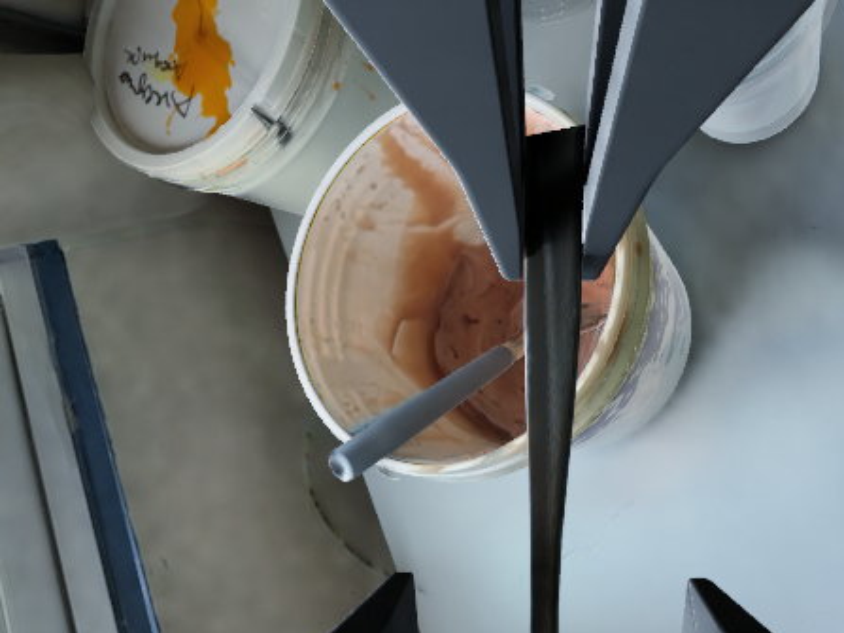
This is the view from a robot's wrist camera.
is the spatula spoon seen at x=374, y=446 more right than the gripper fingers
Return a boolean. False
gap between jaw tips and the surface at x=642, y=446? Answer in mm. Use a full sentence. The gap between the jaw tips and the surface at x=642, y=446 is about 407 mm.
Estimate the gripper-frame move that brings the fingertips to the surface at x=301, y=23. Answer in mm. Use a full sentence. The three-part move needed to put the fingertips on the surface at x=301, y=23 is 137 mm to the left, 77 mm up and 381 mm forward.
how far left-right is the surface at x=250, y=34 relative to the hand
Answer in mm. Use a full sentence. The arm's lateral step to align the jaws with the surface at x=250, y=34 is 176 mm to the left.
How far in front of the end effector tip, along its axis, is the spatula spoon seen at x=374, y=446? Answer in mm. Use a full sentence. The gripper's remaining advance to be level with the spatula spoon seen at x=374, y=446 is 220 mm.
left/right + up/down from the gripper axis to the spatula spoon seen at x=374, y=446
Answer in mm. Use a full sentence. Aligning the claw with the spatula spoon seen at x=374, y=446 in the tool frame takes 75 mm to the left and 106 mm down.
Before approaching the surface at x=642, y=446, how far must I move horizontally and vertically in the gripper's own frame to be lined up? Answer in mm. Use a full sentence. The in-plane displacement from the gripper axis to the surface at x=642, y=446 amounts to 76 mm to the right and 182 mm down.
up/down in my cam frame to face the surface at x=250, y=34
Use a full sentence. Per the wrist feed, pointing the jaws at the surface at x=250, y=34 needs a move up.
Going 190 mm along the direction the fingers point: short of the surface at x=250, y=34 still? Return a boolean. True
